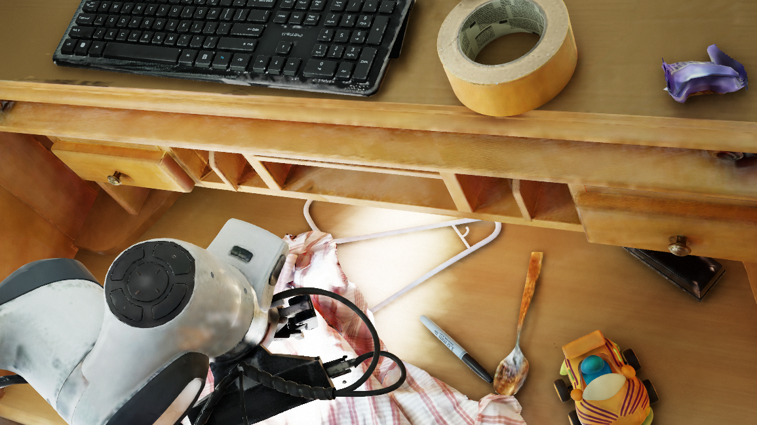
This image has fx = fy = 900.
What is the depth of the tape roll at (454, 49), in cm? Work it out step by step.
Real size ≈ 11.3 cm
Edges: (447, 75), (570, 22)
Size in pixels = √((570 - 447)² + (75 - 22)²) = 134 px
Distance = focal length × real size / size in pixels = 900 × 11.3 / 134 = 75.9 cm
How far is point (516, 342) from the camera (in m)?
1.126
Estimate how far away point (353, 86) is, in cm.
87.5
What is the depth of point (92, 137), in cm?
109.5
